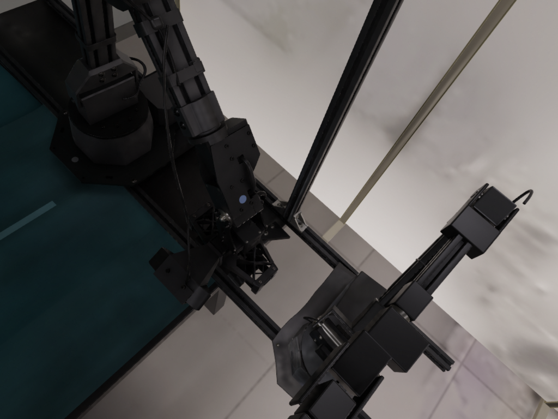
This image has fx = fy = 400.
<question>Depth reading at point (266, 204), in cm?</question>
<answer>roughly 74.8 centimeters</answer>
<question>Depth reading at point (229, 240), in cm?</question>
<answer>roughly 50.3 centimeters</answer>
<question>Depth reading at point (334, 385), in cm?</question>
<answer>roughly 33.8 centimeters</answer>
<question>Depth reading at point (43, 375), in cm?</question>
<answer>roughly 55.3 centimeters</answer>
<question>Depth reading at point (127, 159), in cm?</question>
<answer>roughly 68.0 centimeters</answer>
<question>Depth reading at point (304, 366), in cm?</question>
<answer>roughly 54.1 centimeters</answer>
